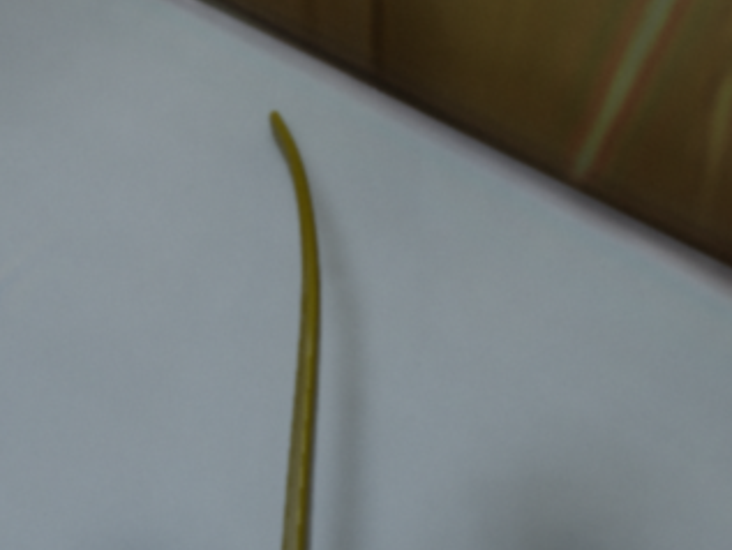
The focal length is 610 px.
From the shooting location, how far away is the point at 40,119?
169 mm

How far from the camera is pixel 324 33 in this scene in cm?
18.1

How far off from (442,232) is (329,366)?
0.138 feet

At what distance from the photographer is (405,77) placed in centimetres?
17.3

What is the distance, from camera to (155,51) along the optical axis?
18.0 centimetres

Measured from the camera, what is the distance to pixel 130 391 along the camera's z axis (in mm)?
131

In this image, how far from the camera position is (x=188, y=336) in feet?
0.45

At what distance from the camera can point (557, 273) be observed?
0.458ft

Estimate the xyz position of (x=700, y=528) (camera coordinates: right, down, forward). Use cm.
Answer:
(6.2, 4.5, 11.4)

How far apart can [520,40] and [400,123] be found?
0.131ft

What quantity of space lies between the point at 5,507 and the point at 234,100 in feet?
0.35

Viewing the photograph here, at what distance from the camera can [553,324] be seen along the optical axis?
0.439 ft

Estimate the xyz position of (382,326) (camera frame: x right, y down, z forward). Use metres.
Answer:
(0.005, 0.010, 0.135)

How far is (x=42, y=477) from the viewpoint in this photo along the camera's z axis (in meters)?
0.12

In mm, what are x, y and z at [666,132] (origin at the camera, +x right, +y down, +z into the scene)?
(69, -33, 131)
